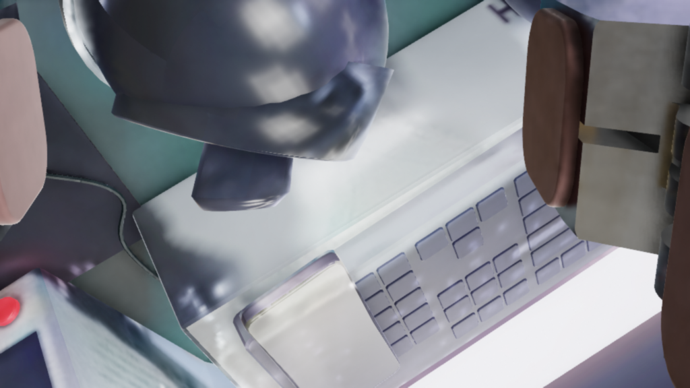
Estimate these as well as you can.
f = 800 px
The spot at pixel <531, 360> appears at a camera distance of 53.4cm.
Of the spot at pixel <294, 191> and the spot at pixel <687, 266>, nearest the camera position is the spot at pixel <687, 266>.
The spot at pixel <449, 179> is at a depth of 42.0cm.
Measured from the camera, the farther of the spot at pixel <178, 97> and the spot at pixel <613, 340> is the spot at pixel <613, 340>.
